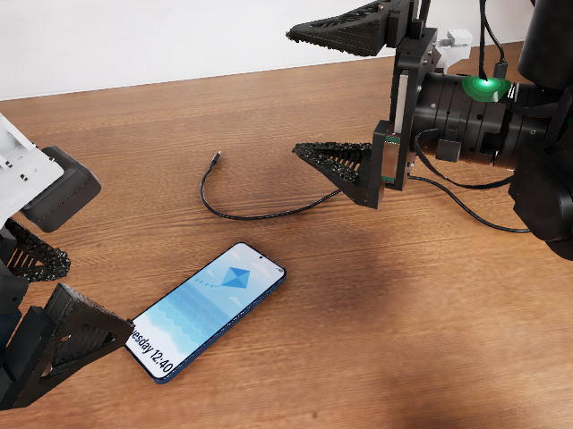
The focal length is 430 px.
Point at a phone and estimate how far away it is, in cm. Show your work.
Pixel: (164, 340)
Edge pixels: (137, 362), (262, 253)
Apparent size = √((262 - 137)² + (362 - 253)²) = 166 px
Physical size ≈ 15.6 cm
Depth = focal length × physical size / apparent size = 430 × 15.6 / 166 = 40.4 cm
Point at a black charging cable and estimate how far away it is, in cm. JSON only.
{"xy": [329, 196], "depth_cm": 52.4}
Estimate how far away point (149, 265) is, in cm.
46.3
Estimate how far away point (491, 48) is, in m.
0.823
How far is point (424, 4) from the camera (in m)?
0.330
